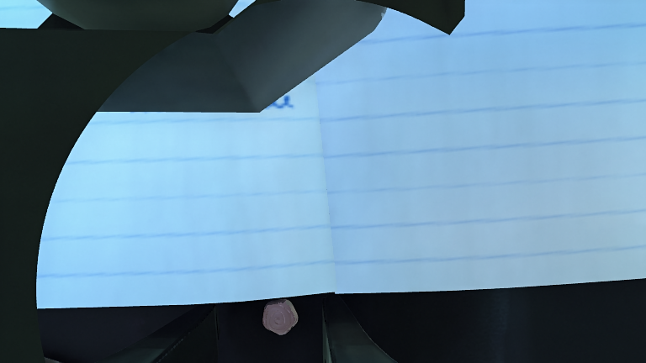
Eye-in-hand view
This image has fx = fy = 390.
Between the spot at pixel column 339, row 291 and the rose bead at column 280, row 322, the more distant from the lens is the rose bead at column 280, row 322.
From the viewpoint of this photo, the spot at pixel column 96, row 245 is 76 mm away.
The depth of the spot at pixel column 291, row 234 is 81 mm.
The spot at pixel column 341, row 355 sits 71 mm from the camera.
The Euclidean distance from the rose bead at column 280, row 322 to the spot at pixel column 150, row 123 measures 67 mm.
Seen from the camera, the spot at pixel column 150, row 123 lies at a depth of 75 mm.
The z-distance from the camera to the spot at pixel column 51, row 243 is 76 mm.
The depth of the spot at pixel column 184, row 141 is 76 mm.
